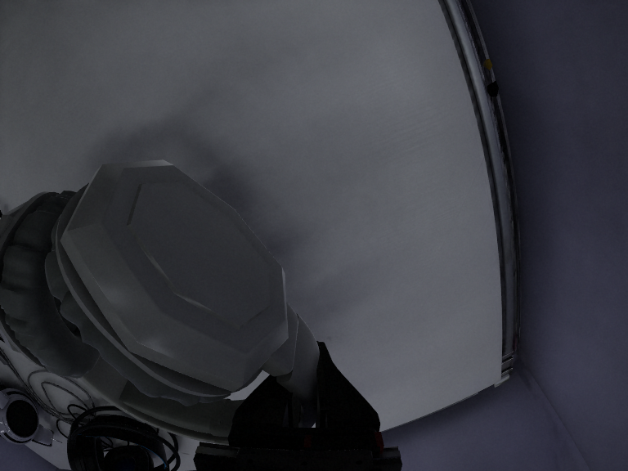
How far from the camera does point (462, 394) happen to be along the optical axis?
41.4cm

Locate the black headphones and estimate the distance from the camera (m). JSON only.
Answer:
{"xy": [137, 459], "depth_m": 0.398}

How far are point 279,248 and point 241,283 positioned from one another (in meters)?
0.152

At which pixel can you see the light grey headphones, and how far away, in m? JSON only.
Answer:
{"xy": [175, 346], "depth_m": 0.089}

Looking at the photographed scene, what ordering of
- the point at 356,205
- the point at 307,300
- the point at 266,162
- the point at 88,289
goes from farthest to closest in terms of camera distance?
1. the point at 307,300
2. the point at 356,205
3. the point at 266,162
4. the point at 88,289

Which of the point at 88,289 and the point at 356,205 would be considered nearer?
the point at 88,289

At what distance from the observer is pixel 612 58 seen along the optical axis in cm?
11.3

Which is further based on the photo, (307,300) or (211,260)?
(307,300)

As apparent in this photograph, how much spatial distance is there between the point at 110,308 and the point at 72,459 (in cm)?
50.5

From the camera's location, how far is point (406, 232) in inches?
10.75

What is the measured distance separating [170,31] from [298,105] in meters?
0.110

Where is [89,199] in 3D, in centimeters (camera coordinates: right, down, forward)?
(-7.5, -1.2, 9.0)

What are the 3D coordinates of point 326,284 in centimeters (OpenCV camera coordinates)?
(1.1, 4.4, 29.0)

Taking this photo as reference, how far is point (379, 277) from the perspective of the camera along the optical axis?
29.2 cm

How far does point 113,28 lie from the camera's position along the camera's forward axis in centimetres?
17.2

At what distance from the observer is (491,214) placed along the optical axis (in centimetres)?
27.3

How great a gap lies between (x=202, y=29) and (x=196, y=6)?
19mm

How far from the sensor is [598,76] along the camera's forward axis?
13.2cm

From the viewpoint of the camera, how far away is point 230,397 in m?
0.361
